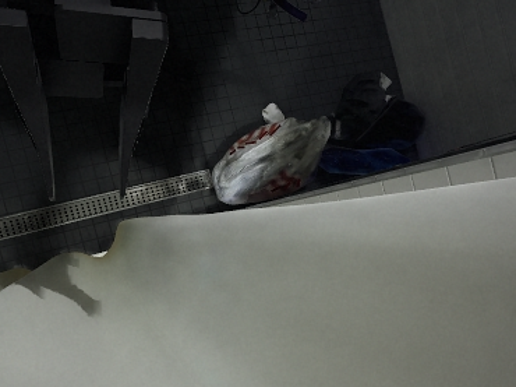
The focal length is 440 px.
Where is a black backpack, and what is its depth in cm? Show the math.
Location: (402, 125)
Edge pixels: (376, 119), (413, 143)
Apparent size = √((413 − 376)² + (143 − 119)²) = 44 px
Physical size ≈ 18.9 cm
Distance from the camera = focal length × physical size / apparent size = 440 × 18.9 / 44 = 189.0 cm
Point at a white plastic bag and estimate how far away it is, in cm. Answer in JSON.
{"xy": [251, 168], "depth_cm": 141.4}
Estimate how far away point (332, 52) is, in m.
1.878
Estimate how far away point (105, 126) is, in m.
1.566
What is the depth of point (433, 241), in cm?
13.7
